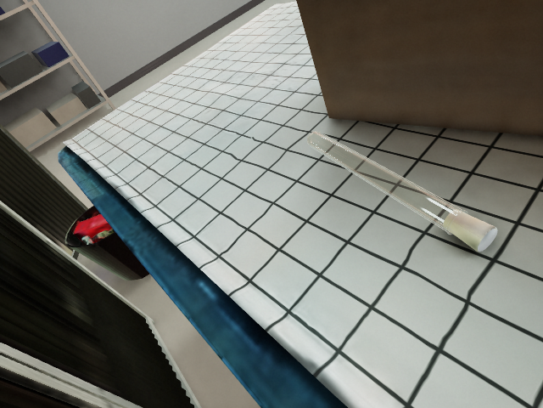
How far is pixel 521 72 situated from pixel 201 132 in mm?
403

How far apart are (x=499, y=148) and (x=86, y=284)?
37.98 inches

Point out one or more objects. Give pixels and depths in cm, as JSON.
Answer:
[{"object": "clear test tube", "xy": [323, 144], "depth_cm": 35.4}]

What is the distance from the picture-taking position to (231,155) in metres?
0.44

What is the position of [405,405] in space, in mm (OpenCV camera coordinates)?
(77, 116, 187)

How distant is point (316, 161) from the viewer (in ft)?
1.21

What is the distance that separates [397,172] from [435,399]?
0.20 meters

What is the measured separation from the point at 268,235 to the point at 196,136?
0.27 meters

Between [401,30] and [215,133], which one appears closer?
[401,30]

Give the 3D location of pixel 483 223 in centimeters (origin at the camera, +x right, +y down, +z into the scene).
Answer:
(14.9, 1.3, 22.8)

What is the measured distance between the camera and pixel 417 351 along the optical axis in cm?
20.4

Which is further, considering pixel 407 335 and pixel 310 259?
pixel 310 259

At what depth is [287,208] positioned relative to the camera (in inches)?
13.04

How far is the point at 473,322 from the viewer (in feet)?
0.67

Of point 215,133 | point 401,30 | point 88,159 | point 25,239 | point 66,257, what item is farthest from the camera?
point 66,257

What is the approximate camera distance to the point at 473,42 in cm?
26.4

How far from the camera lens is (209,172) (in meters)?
0.43

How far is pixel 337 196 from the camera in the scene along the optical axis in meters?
0.32
